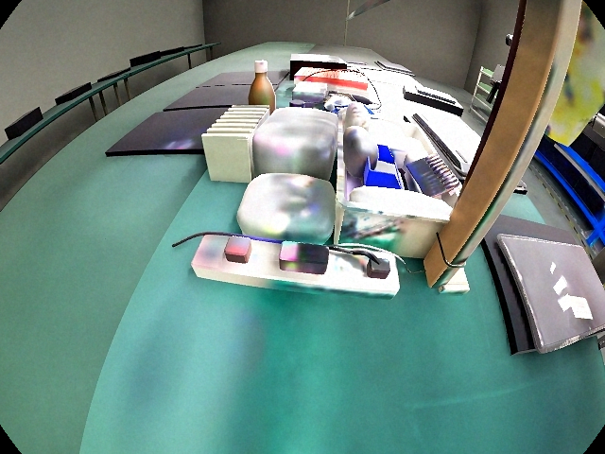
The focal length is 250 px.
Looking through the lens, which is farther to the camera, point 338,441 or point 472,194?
point 472,194

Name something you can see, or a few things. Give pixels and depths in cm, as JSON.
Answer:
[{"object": "grey panel", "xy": [563, 323], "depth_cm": 22.7}, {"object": "upright pole", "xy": [530, 117], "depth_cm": 13.7}, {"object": "white power strip", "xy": [263, 266], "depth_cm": 31.4}]

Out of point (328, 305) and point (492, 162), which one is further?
point (328, 305)

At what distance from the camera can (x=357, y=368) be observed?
0.253 metres

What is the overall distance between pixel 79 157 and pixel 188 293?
2.533ft

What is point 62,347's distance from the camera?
217 millimetres

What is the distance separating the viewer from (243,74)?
3.931 ft

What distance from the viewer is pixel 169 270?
33.6 cm

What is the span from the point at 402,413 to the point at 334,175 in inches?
17.53

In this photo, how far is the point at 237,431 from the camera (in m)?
0.196

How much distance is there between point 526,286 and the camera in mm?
284

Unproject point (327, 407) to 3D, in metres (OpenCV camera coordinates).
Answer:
(0.027, 0.196, 0.221)

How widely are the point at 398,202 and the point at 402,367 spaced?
0.219 meters

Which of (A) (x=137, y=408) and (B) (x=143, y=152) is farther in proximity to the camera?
(B) (x=143, y=152)

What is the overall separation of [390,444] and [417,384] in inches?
3.13

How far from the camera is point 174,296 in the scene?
306mm

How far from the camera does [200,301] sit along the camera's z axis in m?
0.305

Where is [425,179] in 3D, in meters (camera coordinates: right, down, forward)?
(0.212, -0.082, 0.387)
